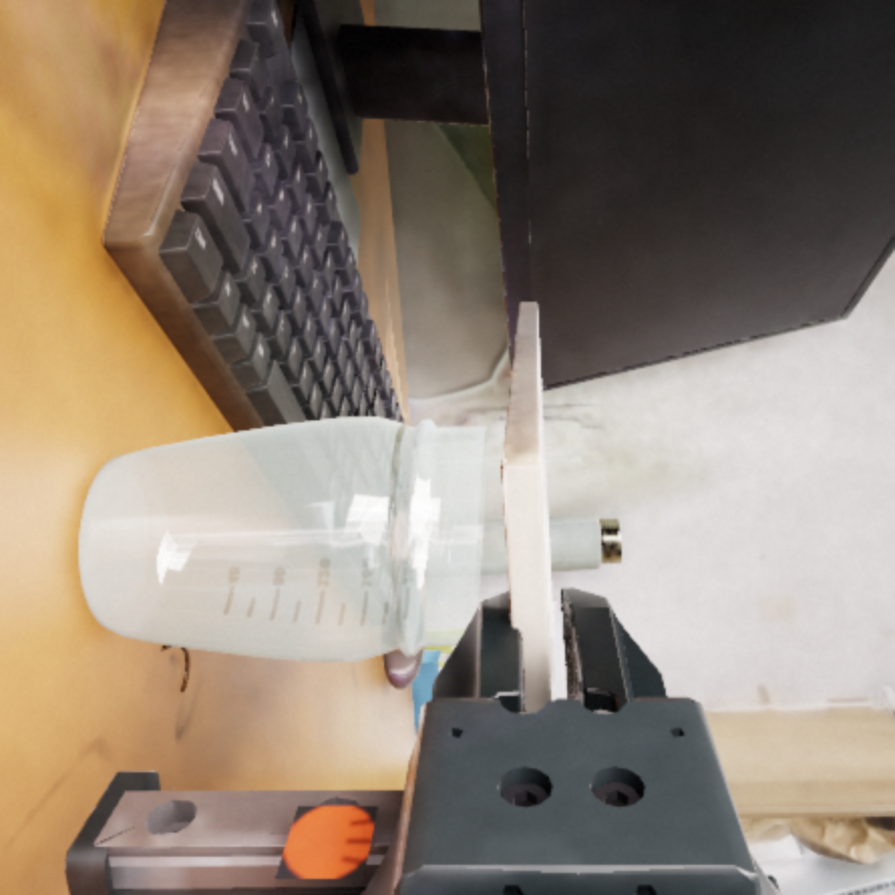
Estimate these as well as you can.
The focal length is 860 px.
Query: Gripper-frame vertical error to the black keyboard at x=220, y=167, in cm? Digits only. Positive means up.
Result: 9.1
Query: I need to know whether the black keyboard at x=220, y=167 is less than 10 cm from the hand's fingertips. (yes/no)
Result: No.
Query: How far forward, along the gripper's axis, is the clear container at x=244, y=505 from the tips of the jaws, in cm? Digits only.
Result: 3.6
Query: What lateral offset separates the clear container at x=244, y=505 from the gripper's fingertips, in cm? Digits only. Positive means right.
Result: -7.4
